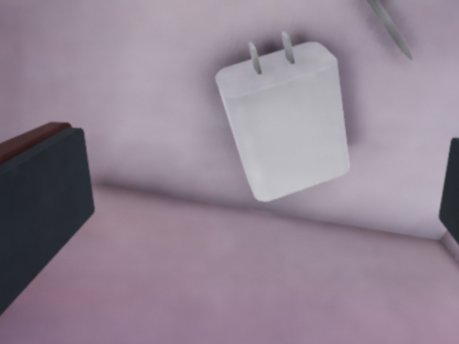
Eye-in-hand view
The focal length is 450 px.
Question: Tell me the distance from the viewpoint to the wide white charger. (in inches)
Answer: about 6.8 inches

Question: What gripper opening do I need for the wide white charger in inches?
Answer: about 1.7 inches

